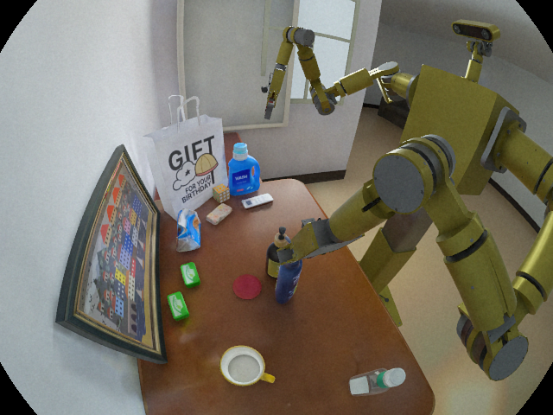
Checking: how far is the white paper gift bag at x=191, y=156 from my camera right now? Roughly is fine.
Looks like 77cm.
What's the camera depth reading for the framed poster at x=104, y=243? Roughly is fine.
40cm from the camera.
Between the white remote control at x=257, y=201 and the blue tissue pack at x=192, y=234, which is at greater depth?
The white remote control is the more distant one.
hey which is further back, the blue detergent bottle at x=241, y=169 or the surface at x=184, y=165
That's the blue detergent bottle at x=241, y=169.
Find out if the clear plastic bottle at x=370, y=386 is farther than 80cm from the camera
Nope.
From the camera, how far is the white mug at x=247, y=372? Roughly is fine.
It's 45cm away.
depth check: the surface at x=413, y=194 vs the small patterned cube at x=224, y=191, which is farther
The small patterned cube at x=224, y=191 is deeper.
